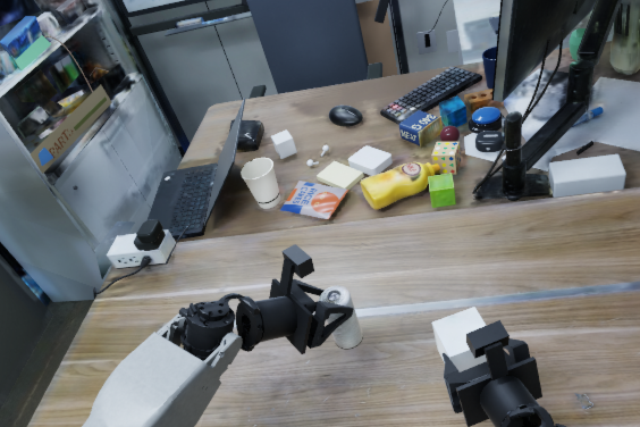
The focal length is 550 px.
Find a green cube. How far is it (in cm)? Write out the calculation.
Pixel: (440, 187)
Edge pixels: (439, 175), (444, 206)
Span in pixels = √((444 - 439)² + (206 - 175)²) = 31 px
True span ≈ 7.3 cm
Distance = focal length · true span / span in pixels = 550 · 7.3 / 31 = 129.5 cm
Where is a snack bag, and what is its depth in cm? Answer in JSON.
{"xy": [317, 203], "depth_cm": 134.4}
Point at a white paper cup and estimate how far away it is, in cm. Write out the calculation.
Pixel: (259, 185)
Edge pixels: (254, 159), (265, 208)
Span in pixels = √((265 - 254)² + (208 - 159)²) = 50 px
True span ≈ 12.8 cm
Distance = focal length · true span / span in pixels = 550 · 12.8 / 50 = 140.8 cm
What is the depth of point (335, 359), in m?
0.982
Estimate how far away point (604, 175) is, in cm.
113.8
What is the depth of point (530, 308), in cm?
95.9
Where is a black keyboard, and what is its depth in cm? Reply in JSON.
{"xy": [453, 78], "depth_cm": 161.4}
